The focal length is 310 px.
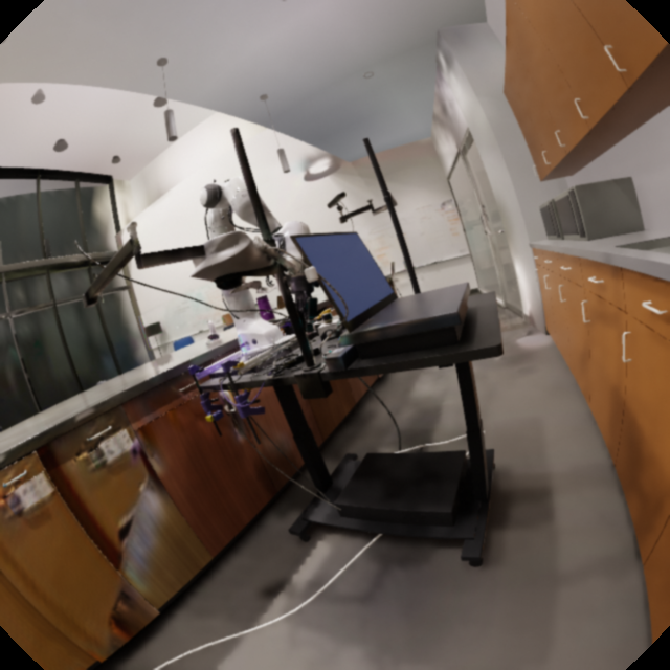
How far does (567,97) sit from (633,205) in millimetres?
660

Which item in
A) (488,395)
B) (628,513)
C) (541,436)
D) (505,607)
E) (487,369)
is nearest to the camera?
(505,607)

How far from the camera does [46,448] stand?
0.612 meters

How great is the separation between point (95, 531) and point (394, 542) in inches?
44.57

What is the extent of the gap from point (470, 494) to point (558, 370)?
1.432 metres

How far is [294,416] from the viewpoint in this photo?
1.264m

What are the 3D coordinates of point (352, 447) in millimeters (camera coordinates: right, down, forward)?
(111, 724, 1873)

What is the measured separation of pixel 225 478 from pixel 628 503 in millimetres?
1628

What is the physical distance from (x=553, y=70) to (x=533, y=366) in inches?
80.10

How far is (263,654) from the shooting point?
59.4cm

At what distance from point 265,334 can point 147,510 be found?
2.771ft

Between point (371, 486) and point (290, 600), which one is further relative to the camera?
point (371, 486)

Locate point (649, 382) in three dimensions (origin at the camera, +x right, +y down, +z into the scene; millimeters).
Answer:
(883, 134, 523)

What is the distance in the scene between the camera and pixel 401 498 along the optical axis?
1.024m

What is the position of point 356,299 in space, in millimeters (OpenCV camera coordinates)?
(57, -93, 803)

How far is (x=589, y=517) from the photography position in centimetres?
70.6

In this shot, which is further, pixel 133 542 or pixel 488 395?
pixel 488 395

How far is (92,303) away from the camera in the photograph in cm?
50.7

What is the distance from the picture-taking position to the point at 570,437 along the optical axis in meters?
1.169

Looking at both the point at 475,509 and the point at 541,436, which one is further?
the point at 541,436

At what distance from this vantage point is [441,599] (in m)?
0.693

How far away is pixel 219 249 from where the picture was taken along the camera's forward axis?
1.777ft

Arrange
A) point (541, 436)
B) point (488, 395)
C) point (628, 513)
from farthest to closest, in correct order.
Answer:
point (488, 395) > point (541, 436) > point (628, 513)
